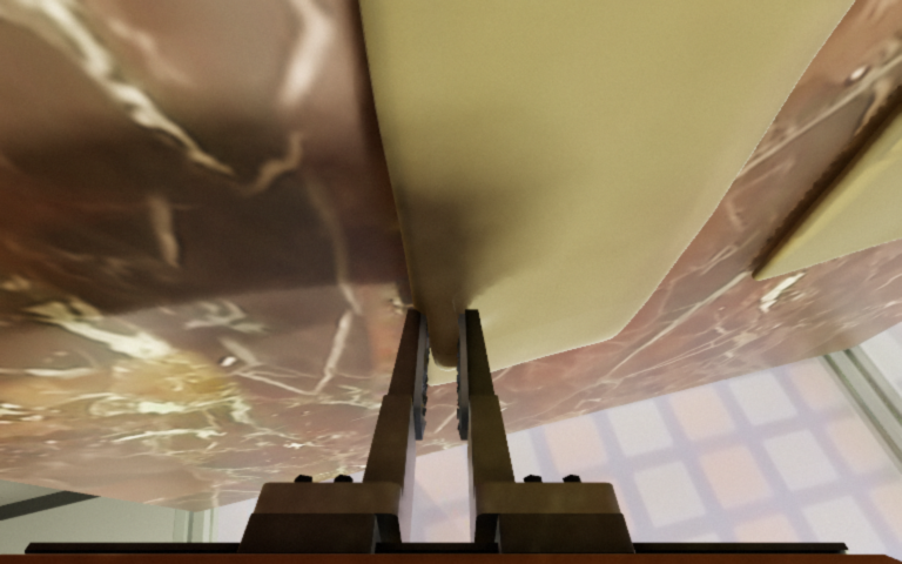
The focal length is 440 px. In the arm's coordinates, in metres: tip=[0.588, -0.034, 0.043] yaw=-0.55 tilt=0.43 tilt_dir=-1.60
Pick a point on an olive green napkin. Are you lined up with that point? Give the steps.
Olive green napkin: pixel (860, 193)
Going straight down, the gripper lands at: (426, 260)
Error right in the picture ≈ 0.179 m
Error up in the picture ≈ 0.002 m
Picture right, in the arm's axes = (cos(yaw), sin(yaw)) = (cos(-0.55), sin(-0.55)) = (0.853, -0.523)
Picture up, in the arm's axes = (-sin(yaw), cos(yaw)) = (0.523, 0.853)
Move = error right × picture right + error up × picture up = 0.179 × (0.853, -0.523) + 0.002 × (0.523, 0.853) = (0.154, -0.092) m
Target = tip + move = (0.588, -0.034) + (0.154, -0.092) = (0.742, -0.126) m
Length of the move = √(0.154² + (-0.092)²) = 0.179 m
Lined up (within 0.02 m)? 0.179 ≥ 0.02, so no
